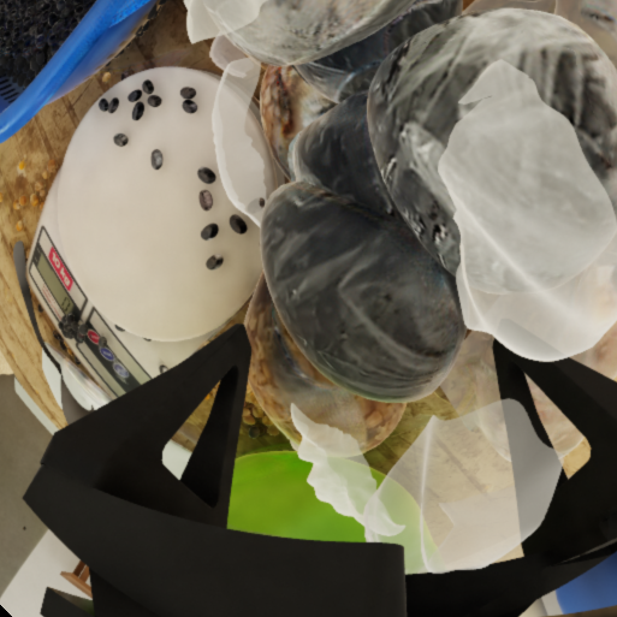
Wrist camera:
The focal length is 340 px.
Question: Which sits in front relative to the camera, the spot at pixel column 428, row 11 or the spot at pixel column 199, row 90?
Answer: spot at pixel column 428, row 11

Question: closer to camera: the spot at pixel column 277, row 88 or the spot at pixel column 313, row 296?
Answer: spot at pixel column 313, row 296

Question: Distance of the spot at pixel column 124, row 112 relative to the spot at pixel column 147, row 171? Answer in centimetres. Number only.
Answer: 3.9

